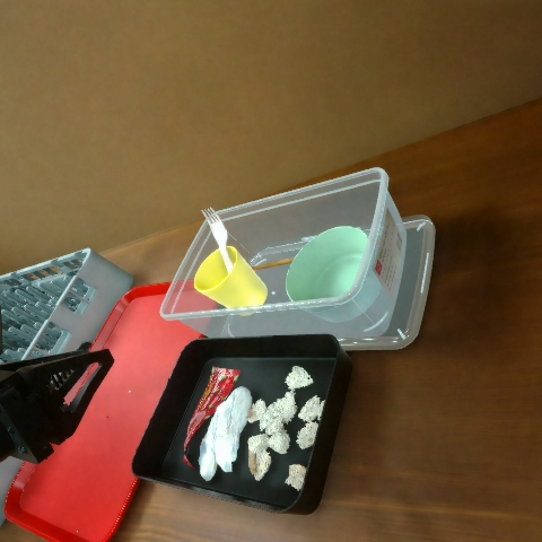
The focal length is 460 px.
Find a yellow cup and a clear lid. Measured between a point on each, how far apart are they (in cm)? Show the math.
Yellow cup: at (248, 291), depth ≈ 63.6 cm
Clear lid: at (404, 325), depth ≈ 51.6 cm
Offset across the image ≈ 19.8 cm
Depth offset = 63.6 - 51.6 = 12.0 cm
Straight-line distance = sqrt(offset across the image^2 + depth offset^2) = sqrt(19.8^2 + 12.0^2) = 23.2 cm
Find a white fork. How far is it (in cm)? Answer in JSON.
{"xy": [216, 226], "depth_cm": 64.8}
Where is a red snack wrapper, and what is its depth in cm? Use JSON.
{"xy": [218, 381], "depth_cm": 62.4}
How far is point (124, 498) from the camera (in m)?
0.593
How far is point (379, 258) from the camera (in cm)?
49.1
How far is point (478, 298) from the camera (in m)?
0.491
